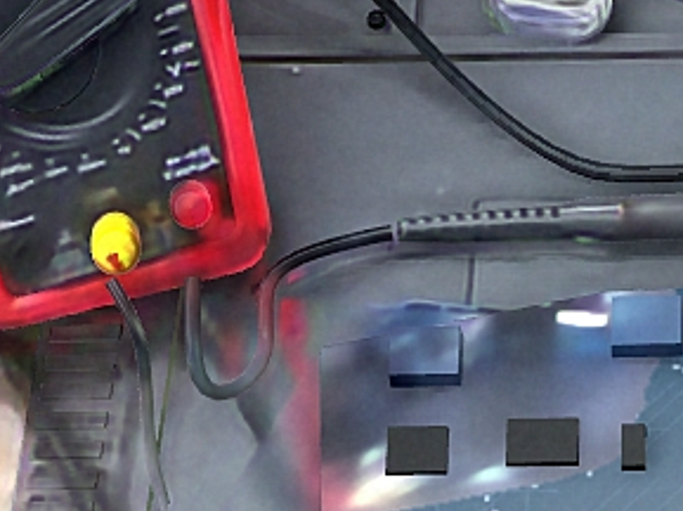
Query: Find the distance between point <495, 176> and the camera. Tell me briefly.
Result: Point <495, 176> sits 69 cm from the camera.
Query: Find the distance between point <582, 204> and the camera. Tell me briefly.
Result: Point <582, 204> sits 67 cm from the camera.
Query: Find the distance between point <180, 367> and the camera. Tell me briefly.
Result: Point <180, 367> sits 68 cm from the camera.
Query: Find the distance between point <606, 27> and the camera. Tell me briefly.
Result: Point <606, 27> sits 71 cm from the camera.
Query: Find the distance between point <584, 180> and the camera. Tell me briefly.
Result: Point <584, 180> sits 69 cm from the camera.
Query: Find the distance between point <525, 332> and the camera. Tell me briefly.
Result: Point <525, 332> sits 66 cm from the camera.
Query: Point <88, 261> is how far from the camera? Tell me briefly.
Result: Judging by eye, point <88, 261> is 66 cm from the camera.
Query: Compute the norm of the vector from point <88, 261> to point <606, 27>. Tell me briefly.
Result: Point <88, 261> and point <606, 27> sit about 13 cm from each other.
